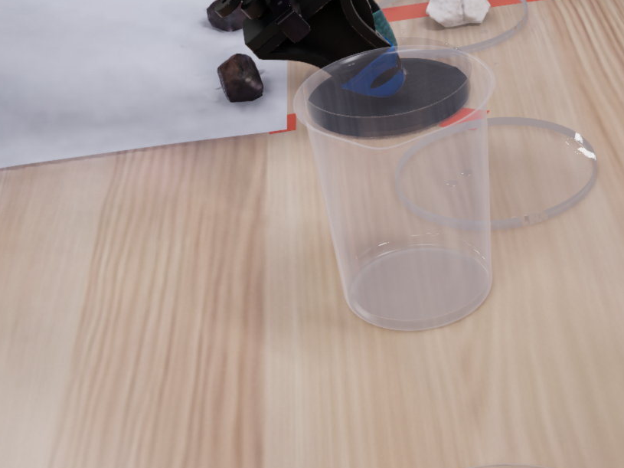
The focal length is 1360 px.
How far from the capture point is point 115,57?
80.9 centimetres

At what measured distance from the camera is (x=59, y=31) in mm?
854

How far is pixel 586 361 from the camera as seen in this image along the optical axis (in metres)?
0.515

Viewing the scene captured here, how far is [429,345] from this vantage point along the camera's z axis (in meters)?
0.537

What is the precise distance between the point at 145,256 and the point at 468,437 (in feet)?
0.649

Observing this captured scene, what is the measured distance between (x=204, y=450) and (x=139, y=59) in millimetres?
354

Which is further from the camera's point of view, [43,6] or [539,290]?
[43,6]

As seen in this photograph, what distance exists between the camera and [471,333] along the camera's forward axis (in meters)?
0.540

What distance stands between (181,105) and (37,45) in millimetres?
147

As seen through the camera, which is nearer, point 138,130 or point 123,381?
point 123,381

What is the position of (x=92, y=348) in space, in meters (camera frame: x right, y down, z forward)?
(-0.092, 0.048, 0.568)

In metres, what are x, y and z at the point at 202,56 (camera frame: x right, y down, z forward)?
(-0.064, -0.103, 0.792)

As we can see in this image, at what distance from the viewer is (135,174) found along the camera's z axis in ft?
2.255

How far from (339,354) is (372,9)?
0.232 meters

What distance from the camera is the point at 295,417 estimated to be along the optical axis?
513mm

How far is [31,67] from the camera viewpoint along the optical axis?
816 mm

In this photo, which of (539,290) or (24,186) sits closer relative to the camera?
(539,290)

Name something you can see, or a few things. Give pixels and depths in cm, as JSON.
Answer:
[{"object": "dark brown stone", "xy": [246, 76], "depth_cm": 72.6}, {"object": "clear plastic beaker", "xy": [427, 219], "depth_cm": 51.4}]
